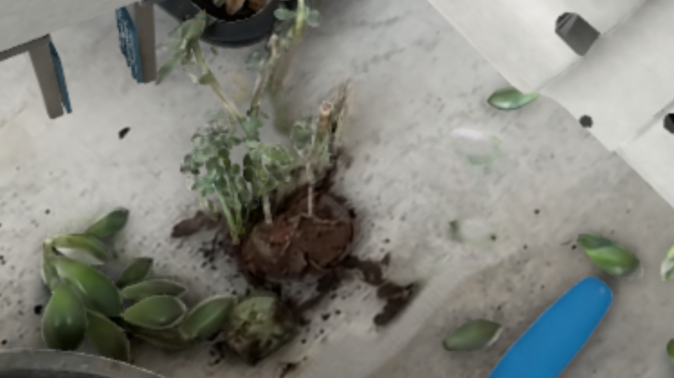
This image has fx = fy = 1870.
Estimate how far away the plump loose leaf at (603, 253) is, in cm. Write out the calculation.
Physical size ≈ 3.7 cm
Edges: (576, 239), (643, 273)
Size in pixels = sqrt((643 - 576)^2 + (273 - 239)^2) = 75 px
Distance = focal length * physical size / size in pixels = 1870 * 3.7 / 75 = 92.3 cm
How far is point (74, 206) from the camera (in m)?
0.902
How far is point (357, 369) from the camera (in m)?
0.892
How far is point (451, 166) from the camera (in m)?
0.934
